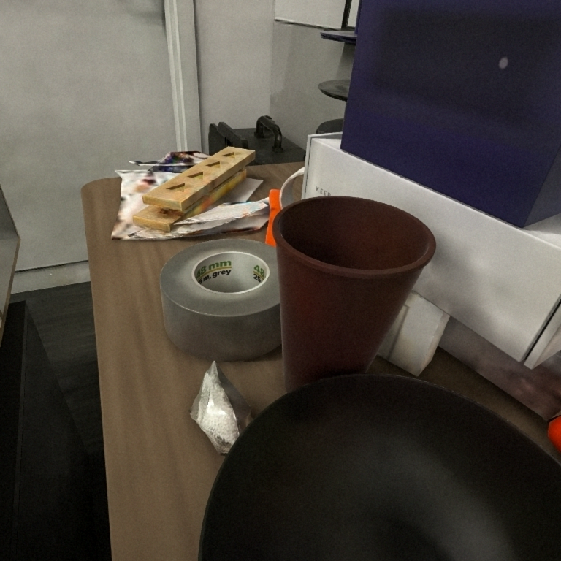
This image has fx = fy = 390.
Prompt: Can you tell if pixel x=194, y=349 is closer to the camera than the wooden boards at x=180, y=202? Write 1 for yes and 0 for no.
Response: 1

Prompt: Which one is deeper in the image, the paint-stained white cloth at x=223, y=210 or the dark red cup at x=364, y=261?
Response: paint-stained white cloth

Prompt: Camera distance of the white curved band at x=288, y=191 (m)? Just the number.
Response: 0.469

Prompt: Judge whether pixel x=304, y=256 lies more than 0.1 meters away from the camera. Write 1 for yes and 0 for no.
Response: 1

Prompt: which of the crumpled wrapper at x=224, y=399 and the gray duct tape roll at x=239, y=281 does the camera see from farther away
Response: gray duct tape roll

